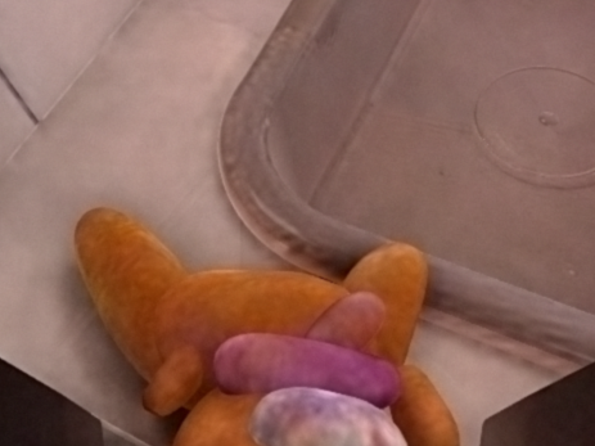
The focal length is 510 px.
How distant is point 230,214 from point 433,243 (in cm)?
9.4

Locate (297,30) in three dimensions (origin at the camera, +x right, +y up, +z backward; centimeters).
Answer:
(-0.1, 5.3, -15.0)

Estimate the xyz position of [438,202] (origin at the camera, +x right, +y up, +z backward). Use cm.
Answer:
(5.4, 0.7, -20.1)

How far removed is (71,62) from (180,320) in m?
0.094

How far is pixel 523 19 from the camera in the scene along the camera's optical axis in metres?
0.249

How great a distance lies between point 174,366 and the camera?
90 millimetres

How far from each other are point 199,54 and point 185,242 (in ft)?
0.205

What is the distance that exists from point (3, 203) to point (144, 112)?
45 millimetres

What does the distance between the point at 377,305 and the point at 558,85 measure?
0.180m

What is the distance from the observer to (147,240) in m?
0.107

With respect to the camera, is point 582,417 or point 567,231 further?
point 567,231

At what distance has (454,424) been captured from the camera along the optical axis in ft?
0.254

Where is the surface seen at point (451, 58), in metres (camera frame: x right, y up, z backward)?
(0.067, 0.071, -0.239)

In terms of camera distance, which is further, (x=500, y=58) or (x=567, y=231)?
(x=500, y=58)

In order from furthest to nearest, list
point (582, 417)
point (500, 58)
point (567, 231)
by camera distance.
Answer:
point (500, 58) → point (567, 231) → point (582, 417)

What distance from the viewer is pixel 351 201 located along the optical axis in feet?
0.665

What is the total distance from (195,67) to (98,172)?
0.043 metres

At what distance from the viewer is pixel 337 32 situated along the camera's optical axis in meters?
0.167

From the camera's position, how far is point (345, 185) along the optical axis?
0.207 m

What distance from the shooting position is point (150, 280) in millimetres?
101

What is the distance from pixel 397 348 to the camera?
0.096m

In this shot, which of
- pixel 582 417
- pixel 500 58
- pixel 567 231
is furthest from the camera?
pixel 500 58
